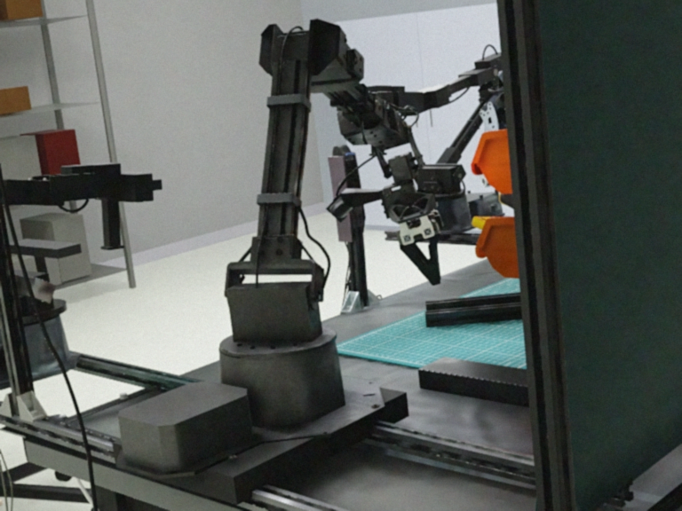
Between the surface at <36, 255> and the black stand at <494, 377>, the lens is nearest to the black stand at <494, 377>.
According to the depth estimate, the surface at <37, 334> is 1.47 meters from the camera.
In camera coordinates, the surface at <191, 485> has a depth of 1.06 meters.
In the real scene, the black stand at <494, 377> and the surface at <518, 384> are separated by 0.04 meters, point to point.
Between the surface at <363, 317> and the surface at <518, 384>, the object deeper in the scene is the surface at <363, 317>.
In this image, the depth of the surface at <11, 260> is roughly 1.28 meters.
